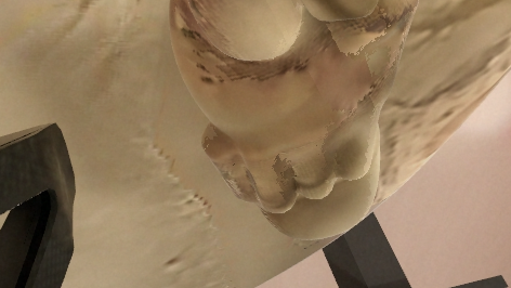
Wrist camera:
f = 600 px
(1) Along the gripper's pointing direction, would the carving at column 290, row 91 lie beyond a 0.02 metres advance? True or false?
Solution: True
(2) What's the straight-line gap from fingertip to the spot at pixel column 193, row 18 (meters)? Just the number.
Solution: 0.054
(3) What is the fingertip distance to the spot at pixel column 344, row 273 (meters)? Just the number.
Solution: 0.446
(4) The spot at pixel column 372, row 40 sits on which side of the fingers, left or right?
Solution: right
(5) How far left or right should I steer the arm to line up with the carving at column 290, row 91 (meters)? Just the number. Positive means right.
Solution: -0.006
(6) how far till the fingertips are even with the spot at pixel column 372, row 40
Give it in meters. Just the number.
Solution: 0.051
